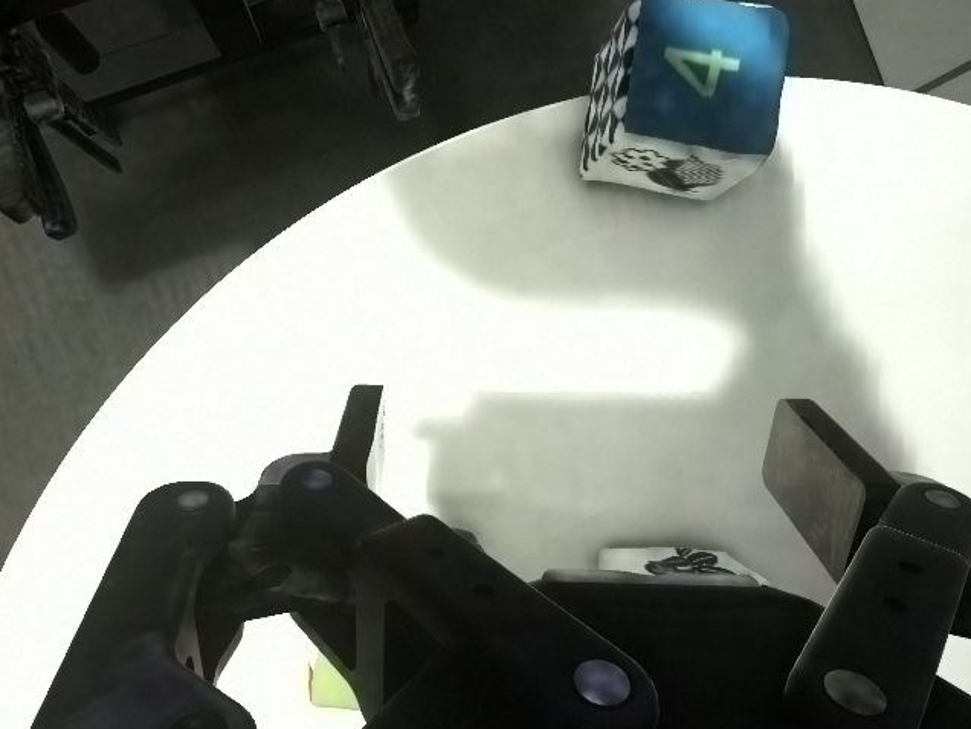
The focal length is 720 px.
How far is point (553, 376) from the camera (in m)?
0.43
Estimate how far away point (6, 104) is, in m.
0.42
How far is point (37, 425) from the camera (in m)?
1.13
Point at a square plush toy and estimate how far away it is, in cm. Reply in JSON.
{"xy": [678, 133], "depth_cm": 34.8}
